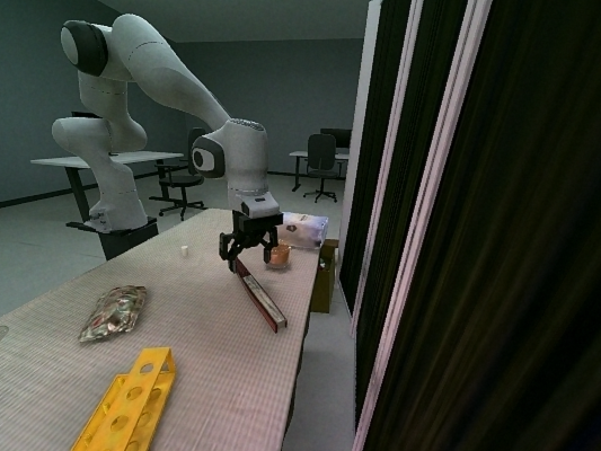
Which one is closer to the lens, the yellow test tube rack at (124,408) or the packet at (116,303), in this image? I'd say the yellow test tube rack.
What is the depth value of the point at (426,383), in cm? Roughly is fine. The depth is 45 cm.
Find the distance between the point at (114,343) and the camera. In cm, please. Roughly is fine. About 42 cm from the camera.
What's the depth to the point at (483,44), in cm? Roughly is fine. 32 cm.
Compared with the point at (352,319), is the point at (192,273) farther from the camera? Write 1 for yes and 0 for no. 0
